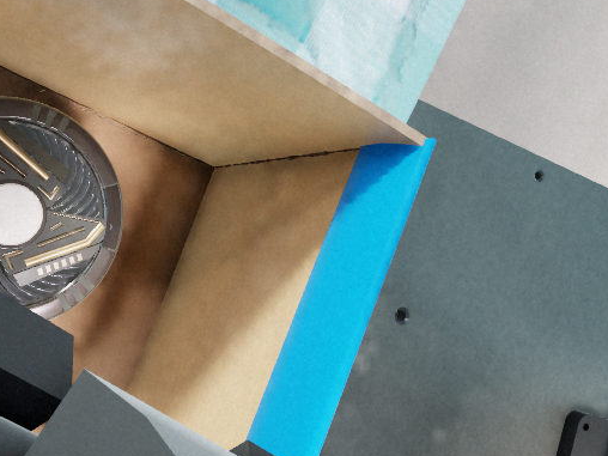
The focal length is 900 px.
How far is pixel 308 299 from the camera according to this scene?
0.19 meters

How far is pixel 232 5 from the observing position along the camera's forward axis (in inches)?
11.19

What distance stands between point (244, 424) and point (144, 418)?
0.17 meters

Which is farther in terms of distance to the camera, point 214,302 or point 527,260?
point 527,260

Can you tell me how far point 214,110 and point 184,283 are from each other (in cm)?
6.5

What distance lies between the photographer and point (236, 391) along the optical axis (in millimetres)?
209

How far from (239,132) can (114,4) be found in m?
0.06

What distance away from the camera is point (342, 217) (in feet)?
0.64

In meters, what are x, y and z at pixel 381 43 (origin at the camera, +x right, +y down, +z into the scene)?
(0.027, -0.064, 0.310)

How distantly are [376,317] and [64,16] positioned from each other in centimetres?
46.4

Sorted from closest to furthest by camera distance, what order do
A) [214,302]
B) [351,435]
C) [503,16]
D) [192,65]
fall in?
1. [192,65]
2. [214,302]
3. [351,435]
4. [503,16]

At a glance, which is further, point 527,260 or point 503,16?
point 503,16

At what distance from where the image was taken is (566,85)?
125.0cm

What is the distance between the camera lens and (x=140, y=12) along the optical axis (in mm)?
175

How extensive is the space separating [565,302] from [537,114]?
56.8 cm

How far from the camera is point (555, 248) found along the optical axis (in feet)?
2.32

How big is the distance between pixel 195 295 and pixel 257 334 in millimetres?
47

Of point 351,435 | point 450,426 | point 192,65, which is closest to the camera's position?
point 192,65

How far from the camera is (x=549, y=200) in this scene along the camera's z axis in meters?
0.70

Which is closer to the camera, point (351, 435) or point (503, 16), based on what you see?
point (351, 435)

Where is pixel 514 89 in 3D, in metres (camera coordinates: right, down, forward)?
(0.285, -0.188, 1.206)

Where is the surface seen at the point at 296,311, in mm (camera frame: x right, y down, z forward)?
(-2, 18, 194)

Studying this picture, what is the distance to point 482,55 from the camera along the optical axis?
1.18 meters
